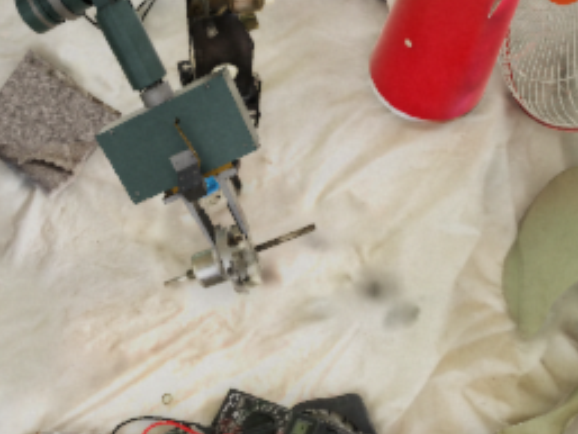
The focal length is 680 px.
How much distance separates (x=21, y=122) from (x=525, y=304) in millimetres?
691

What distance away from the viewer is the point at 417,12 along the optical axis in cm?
87.7

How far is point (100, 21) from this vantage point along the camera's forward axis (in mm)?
700

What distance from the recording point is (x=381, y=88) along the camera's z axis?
991mm

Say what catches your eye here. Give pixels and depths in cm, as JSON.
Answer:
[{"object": "red kettle", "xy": [430, 39], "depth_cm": 88.4}, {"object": "metal motor rotor", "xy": [248, 259], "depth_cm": 79.6}]

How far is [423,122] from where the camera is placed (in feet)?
3.238

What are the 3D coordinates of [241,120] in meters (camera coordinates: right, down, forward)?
(-0.050, -0.094, 0.726)

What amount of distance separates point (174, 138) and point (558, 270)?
492 mm

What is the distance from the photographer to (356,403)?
78.2 cm

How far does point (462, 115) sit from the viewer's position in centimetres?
99.3

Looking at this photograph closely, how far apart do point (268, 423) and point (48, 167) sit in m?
0.440

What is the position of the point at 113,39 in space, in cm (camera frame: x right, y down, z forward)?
(-17.3, -16.7, 70.3)

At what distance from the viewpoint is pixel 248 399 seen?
0.751 metres

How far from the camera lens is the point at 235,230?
2.703 feet
